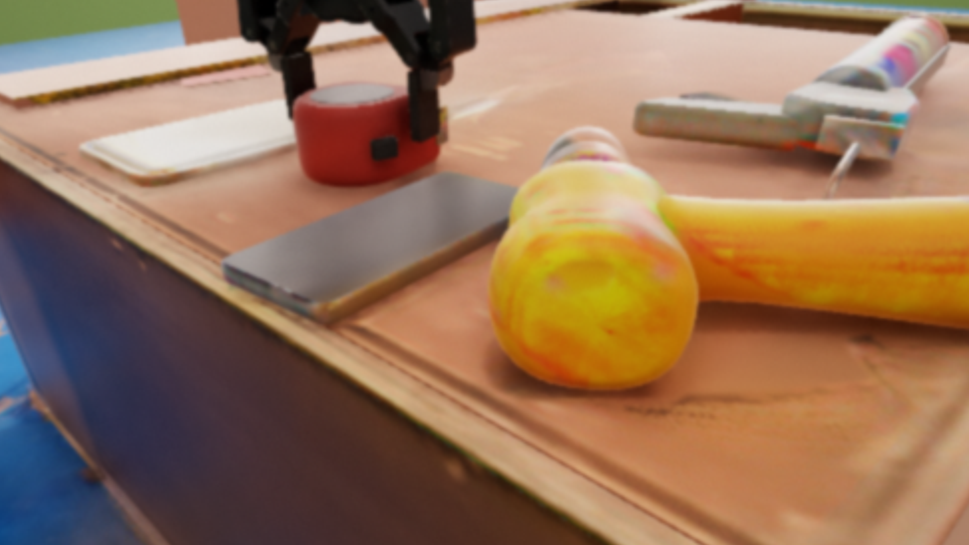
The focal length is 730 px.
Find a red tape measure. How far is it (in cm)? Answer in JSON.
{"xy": [365, 120], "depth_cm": 41.0}
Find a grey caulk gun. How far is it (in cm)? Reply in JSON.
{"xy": [856, 116], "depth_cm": 40.5}
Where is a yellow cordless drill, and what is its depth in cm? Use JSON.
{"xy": [566, 271], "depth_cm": 22.3}
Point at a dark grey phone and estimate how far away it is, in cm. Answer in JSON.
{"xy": [373, 257], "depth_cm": 32.4}
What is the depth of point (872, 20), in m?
1.02
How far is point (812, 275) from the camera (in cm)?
25.8
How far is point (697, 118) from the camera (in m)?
0.44
